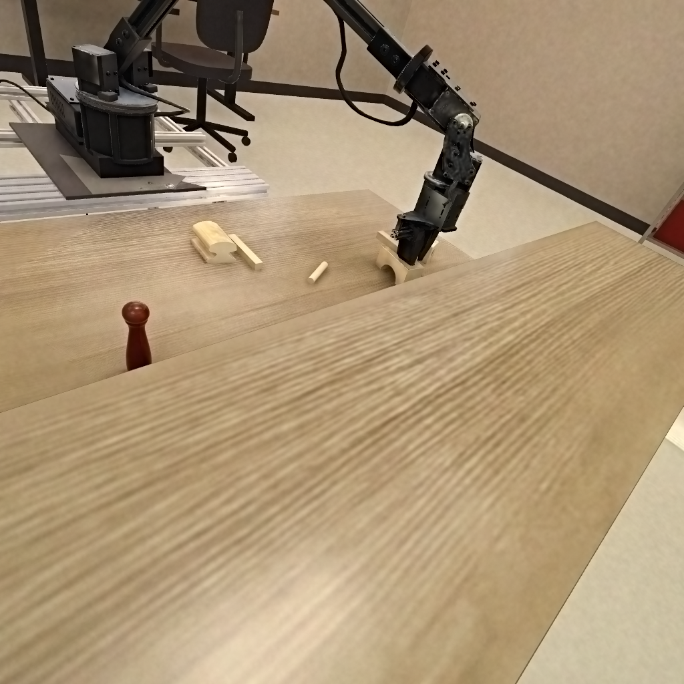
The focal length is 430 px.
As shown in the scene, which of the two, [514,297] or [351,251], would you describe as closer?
[514,297]

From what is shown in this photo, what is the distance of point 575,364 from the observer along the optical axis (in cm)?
28.6

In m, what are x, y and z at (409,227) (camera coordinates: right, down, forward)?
(0.082, -0.139, 0.525)

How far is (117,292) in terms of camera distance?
0.427 m

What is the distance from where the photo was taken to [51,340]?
362 mm

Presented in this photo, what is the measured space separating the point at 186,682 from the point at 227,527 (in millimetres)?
44

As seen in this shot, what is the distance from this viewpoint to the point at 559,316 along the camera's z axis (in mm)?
332

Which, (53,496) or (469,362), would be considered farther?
(469,362)

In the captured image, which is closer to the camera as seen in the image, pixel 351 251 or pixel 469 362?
pixel 469 362

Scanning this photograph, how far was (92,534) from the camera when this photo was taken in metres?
0.138

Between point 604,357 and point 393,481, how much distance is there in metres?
0.208

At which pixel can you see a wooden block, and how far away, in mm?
[212, 250], 494 mm

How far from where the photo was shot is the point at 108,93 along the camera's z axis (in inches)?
20.49

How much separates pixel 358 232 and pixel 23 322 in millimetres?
446

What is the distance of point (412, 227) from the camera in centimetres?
52.2

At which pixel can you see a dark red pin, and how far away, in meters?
(137, 324), 0.318 meters

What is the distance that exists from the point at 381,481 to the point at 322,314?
11.1 cm

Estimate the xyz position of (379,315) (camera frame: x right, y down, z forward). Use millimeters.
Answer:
(23, -17, 272)

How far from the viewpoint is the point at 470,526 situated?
0.574 ft
